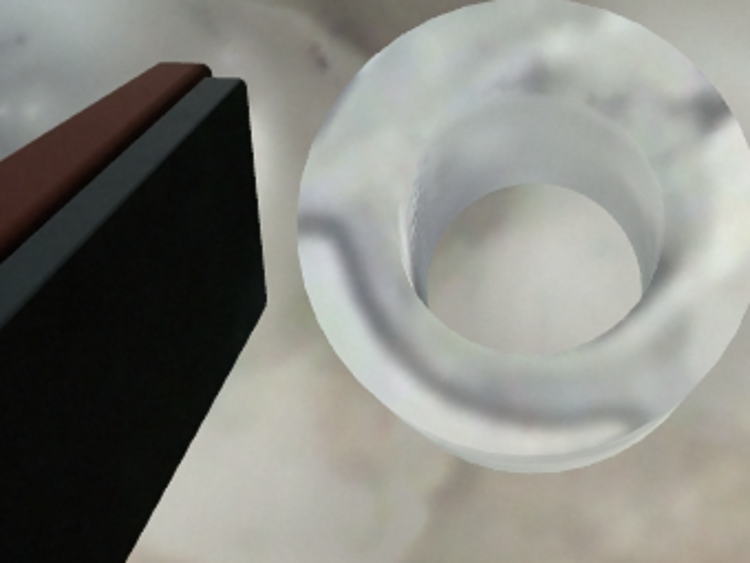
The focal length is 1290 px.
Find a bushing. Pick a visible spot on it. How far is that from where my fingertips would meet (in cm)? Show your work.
Where the fingertips would meet: pixel (592, 187), depth ~ 10.8 cm
Bushing: pixel (700, 217), depth ~ 10.5 cm
Forward = object depth - fingertip depth = 10.5 - 10.8 = -0.3 cm
Right of the fingertips ~ 0.9 cm
Down from the fingertips ~ 0.3 cm
Straight-line distance = sqrt(forward**2 + right**2 + down**2) = sqrt((-0.3)**2 + 0.9**2 + 0.3**2) = 1.0 cm
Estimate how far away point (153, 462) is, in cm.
8.0
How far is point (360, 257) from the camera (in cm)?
10.5
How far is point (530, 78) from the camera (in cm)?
10.7
